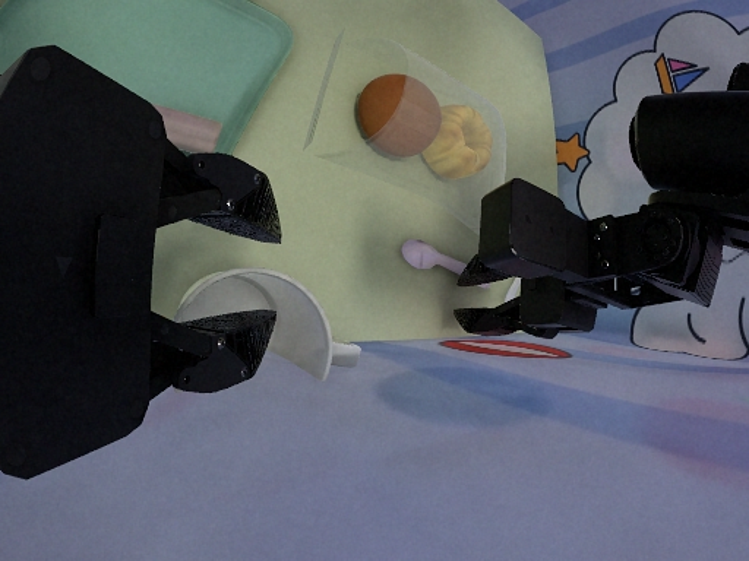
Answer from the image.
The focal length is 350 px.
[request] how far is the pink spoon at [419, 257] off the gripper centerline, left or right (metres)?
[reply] right: 0.081
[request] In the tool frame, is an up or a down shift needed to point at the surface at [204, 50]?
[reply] up
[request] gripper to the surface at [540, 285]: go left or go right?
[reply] right
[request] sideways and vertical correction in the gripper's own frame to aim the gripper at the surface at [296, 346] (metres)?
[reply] left: 0.004 / down: 0.050
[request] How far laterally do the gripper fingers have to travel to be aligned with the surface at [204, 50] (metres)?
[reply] left: 0.098
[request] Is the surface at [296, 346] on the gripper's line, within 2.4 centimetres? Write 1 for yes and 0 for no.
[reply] 0
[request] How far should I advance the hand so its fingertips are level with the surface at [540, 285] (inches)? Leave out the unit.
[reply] 3.5
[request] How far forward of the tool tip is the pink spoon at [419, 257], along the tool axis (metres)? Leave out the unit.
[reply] 0.188
